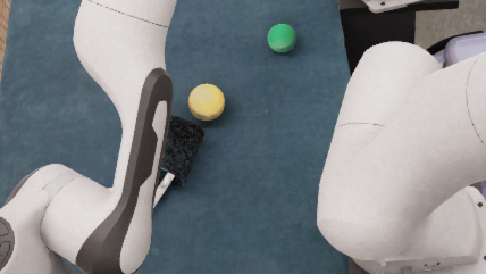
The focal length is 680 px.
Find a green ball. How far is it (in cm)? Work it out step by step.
Location: (277, 38)
Opposite edges: (267, 38), (296, 38)
Apparent size = 296 - 267 = 29 px
True size: about 5.2 cm
Depth = focal length * true size / apparent size = 680 * 5.2 / 29 = 121.9 cm
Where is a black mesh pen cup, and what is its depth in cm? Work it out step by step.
Location: (193, 130)
Opposite edges: (175, 186), (188, 120)
Apparent size = sqrt((188 - 175)^2 + (186 - 120)^2) = 67 px
True size: about 12.1 cm
Depth = focal length * true size / apparent size = 680 * 12.1 / 67 = 122.8 cm
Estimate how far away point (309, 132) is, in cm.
117.6
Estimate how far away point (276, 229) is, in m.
1.105
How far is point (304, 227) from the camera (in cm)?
109.5
